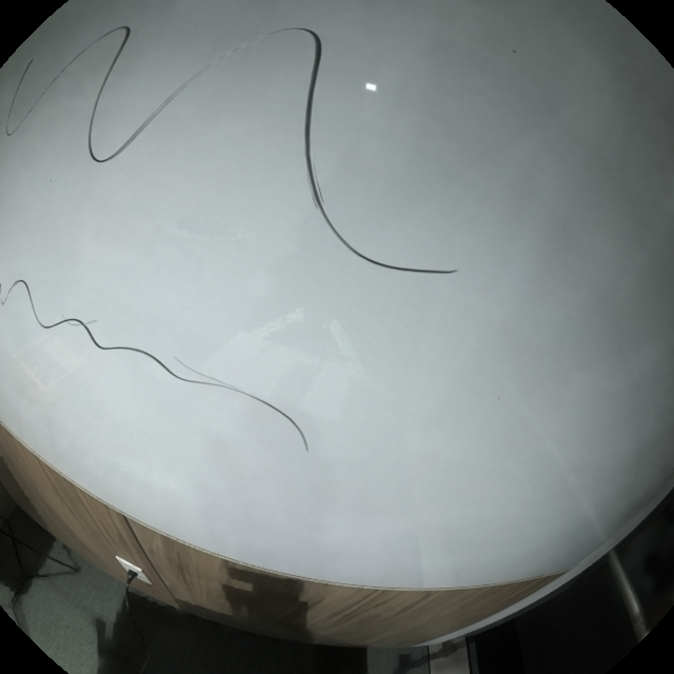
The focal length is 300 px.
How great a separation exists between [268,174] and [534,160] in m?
0.16

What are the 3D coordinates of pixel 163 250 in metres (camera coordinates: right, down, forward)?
(-0.112, -0.056, 0.164)

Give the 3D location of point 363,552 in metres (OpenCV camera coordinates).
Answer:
(0.032, 0.260, 0.292)

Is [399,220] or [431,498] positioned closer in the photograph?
[399,220]

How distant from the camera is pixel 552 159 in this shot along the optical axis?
0.409 ft

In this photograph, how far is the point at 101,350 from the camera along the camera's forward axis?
0.657 feet

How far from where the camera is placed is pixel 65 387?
0.740 ft

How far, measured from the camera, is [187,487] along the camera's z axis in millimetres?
262

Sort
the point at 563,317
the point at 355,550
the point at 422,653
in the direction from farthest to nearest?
the point at 422,653, the point at 355,550, the point at 563,317

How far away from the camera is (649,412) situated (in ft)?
0.64

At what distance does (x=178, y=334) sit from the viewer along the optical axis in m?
0.19

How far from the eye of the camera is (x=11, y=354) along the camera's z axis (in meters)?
0.22

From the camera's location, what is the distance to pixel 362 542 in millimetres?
281

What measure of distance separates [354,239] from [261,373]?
4.17 inches

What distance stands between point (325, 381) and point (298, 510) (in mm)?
159

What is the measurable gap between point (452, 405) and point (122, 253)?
0.851 feet

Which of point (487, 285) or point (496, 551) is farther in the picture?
point (496, 551)
